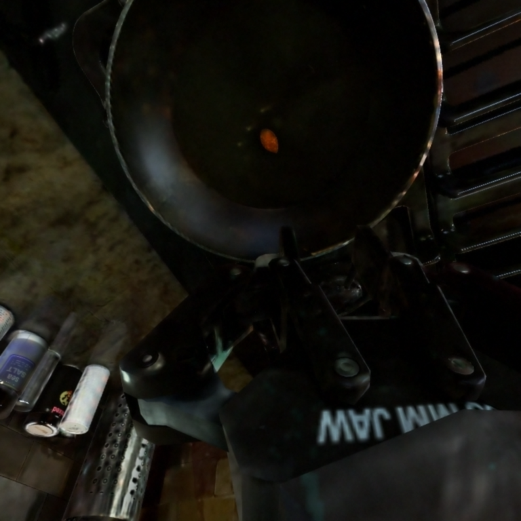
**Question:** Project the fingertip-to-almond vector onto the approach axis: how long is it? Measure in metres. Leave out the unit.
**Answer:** 0.092

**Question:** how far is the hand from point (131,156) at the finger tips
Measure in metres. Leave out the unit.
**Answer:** 0.141

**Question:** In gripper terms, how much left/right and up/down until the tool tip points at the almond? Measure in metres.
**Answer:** left 0.026, then up 0.038

